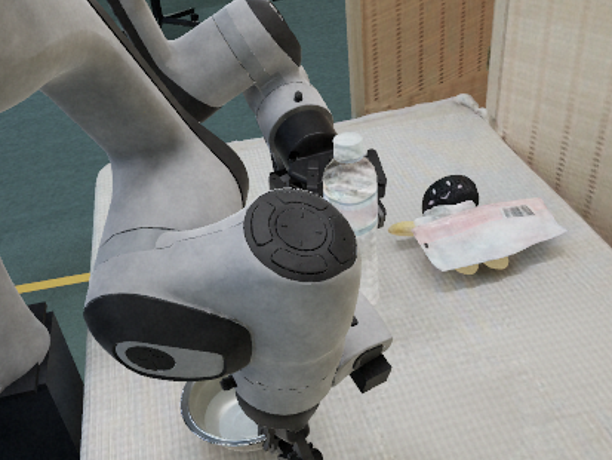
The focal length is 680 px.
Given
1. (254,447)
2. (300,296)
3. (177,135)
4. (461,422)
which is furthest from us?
(461,422)

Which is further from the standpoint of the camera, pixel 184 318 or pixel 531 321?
pixel 531 321

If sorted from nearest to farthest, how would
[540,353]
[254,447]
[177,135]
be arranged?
[177,135] < [254,447] < [540,353]

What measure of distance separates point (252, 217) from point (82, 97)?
128 millimetres

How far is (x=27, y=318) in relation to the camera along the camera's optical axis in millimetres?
846

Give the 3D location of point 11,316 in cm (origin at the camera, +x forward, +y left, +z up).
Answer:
(81.3, 36.1, -10.6)

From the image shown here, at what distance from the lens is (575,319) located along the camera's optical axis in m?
0.84

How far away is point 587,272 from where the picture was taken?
35.73 inches

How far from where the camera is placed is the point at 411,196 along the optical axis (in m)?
1.09

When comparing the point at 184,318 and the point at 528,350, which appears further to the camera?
the point at 528,350

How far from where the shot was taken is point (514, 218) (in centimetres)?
94.1

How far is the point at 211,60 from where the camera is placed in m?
0.80

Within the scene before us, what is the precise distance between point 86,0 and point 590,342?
681 millimetres

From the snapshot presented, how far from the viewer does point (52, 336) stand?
0.91 meters

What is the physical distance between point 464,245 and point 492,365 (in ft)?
0.58

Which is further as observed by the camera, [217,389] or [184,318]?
[217,389]

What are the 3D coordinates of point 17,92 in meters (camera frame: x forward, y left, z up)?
(0.299, 0.129, 0.061)

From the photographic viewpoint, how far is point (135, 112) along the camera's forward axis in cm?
42.7

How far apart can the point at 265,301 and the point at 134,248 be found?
9.3 cm

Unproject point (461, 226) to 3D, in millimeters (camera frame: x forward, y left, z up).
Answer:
(925, -211, 4)

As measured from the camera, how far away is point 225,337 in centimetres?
41.1

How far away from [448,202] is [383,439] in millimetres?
385

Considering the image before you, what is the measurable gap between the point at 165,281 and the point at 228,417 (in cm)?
37.1
